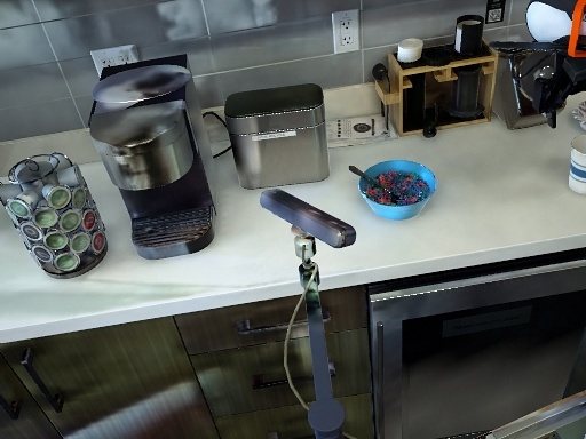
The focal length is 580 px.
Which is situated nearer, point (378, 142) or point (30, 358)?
point (30, 358)

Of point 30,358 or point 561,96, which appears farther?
point 30,358

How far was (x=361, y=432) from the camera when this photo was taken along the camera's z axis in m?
1.663

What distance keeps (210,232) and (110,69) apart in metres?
0.453

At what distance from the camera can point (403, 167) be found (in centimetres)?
139.1

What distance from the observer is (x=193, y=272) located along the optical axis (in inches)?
50.34

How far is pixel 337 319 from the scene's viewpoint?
1.333m

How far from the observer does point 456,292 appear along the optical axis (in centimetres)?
123.7

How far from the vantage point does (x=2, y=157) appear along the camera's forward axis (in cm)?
162.0

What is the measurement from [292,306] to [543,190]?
25.32 inches

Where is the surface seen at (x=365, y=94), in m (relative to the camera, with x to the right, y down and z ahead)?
(0.204, -0.351, 1.622)

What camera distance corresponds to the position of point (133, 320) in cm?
124.6

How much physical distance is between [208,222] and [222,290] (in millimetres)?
190

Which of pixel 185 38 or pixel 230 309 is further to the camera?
pixel 185 38

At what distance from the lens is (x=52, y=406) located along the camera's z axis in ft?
4.662

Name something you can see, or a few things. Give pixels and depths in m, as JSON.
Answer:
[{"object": "pod coffee machine", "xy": [157, 122], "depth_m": 1.145}, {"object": "steel container", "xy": [255, 126], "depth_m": 1.357}, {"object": "drawer", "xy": [246, 373], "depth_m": 1.424}]

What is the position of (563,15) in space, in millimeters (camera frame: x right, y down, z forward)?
(368, -278, 788)

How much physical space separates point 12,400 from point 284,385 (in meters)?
0.658
